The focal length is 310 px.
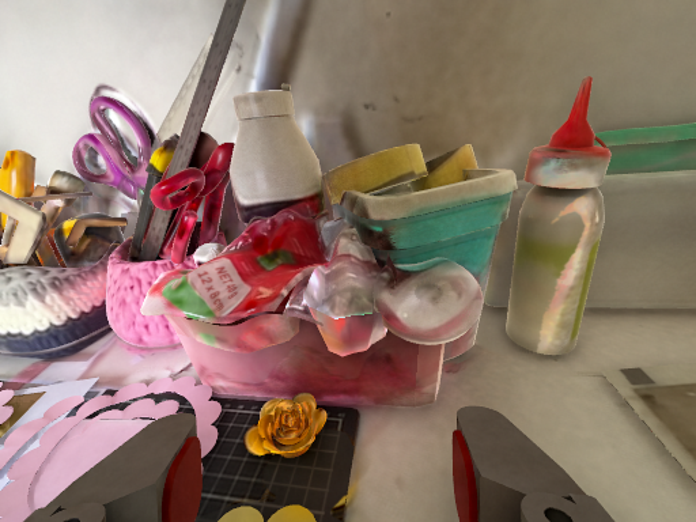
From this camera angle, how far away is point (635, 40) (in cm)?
22.4

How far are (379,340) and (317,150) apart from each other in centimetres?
19.6

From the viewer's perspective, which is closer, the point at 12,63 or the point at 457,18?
the point at 457,18

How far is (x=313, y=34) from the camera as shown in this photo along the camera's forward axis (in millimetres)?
254

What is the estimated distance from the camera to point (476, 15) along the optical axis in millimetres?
233

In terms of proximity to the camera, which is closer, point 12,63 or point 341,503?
point 341,503

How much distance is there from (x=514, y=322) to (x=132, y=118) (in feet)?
1.287

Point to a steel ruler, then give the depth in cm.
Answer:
[207, 80], 22.5 cm

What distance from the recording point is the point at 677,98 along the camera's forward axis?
0.768 feet

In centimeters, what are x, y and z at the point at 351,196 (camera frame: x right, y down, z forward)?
(0.2, -3.9, 18.3)

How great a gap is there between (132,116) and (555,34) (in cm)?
37.4

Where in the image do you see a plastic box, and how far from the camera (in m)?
[408, 241], 0.163 m

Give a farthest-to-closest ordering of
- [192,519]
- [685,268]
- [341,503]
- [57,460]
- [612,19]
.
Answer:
[685,268], [612,19], [57,460], [341,503], [192,519]

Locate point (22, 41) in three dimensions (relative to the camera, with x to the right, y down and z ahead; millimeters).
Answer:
(-313, -211, 294)

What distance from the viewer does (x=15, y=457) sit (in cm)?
18.8

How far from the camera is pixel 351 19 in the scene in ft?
0.807

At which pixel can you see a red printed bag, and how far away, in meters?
(267,269), 0.186 meters

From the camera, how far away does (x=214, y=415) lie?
7.98 inches

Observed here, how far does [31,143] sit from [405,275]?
0.439m

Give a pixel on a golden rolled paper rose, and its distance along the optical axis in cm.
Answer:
(277, 419), 18.5 cm

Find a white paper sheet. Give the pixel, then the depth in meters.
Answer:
(78,388), 0.239 meters

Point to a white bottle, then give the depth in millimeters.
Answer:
(276, 185), 199 millimeters

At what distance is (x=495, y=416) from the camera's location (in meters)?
0.125
